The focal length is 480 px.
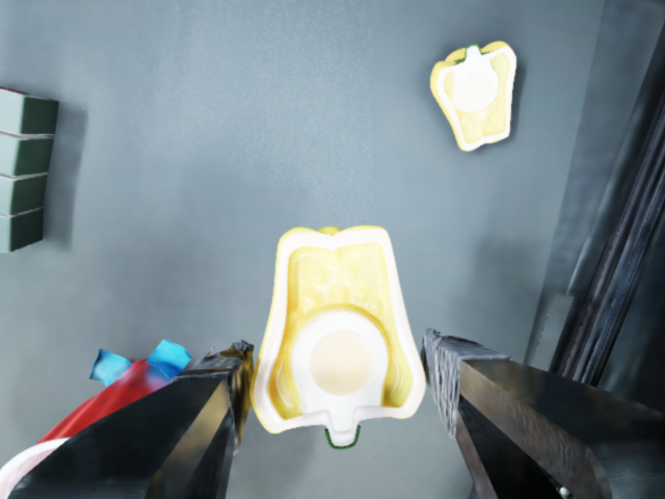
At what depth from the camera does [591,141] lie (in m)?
0.32

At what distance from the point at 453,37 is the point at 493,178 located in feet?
0.30

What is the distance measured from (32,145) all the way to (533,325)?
1.135ft

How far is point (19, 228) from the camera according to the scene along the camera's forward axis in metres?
0.28

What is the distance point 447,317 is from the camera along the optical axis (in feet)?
1.13

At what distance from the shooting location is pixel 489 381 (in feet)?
0.33

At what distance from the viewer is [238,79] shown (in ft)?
0.97

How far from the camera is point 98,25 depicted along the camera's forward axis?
0.28 m

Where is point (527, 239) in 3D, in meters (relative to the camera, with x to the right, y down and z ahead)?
(0.133, -0.007, 0.334)

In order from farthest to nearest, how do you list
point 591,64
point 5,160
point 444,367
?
point 591,64, point 5,160, point 444,367

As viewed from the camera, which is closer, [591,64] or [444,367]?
[444,367]

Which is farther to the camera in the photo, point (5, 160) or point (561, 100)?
point (561, 100)

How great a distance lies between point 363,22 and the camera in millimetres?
292

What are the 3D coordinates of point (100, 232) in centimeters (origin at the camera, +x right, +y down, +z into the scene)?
(-15.2, -1.1, 31.0)

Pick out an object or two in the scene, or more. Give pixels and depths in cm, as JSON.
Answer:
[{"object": "yellow toy bell pepper", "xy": [490, 73], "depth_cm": 28.1}]

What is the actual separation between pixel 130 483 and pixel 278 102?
0.26 m

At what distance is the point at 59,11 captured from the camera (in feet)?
0.91

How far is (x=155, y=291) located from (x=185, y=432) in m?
0.26
